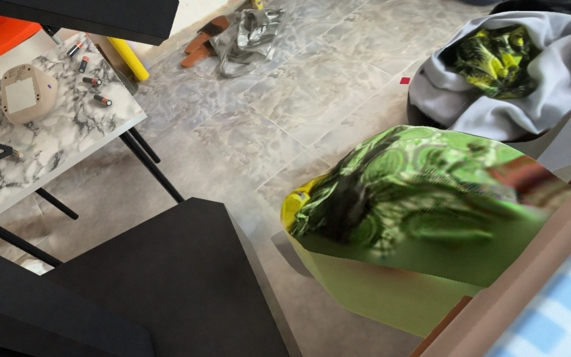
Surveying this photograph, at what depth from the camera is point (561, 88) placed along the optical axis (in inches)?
27.60

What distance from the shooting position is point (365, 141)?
782 mm

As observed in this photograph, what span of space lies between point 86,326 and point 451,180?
22.89 inches

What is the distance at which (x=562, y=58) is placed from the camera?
0.737 m

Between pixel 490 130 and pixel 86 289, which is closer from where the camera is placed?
pixel 490 130

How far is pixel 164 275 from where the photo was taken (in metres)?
0.812

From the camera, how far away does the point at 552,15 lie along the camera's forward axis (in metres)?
0.794

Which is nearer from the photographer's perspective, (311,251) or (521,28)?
(311,251)

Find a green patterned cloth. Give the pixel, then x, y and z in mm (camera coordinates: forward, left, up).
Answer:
(376, 240), at (573, -136, -94)

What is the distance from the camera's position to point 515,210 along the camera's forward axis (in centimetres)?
52.3

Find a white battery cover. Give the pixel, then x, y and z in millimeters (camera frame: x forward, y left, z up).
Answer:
(19, 91), at (891, 596, 192)

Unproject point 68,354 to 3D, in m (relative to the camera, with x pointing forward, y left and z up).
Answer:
(0.540, 0.306, -0.249)

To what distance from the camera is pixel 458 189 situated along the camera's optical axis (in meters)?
0.563

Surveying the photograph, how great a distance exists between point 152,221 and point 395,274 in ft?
1.926

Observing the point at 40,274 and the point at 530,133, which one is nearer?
the point at 530,133

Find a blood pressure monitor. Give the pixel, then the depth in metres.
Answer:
[47,92], 0.903 metres

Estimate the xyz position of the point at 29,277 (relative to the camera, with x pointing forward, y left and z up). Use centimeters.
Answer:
(50.5, 33.3, -13.1)

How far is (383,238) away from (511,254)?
16.5cm

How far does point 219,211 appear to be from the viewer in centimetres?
87.7

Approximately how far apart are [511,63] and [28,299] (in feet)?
3.000
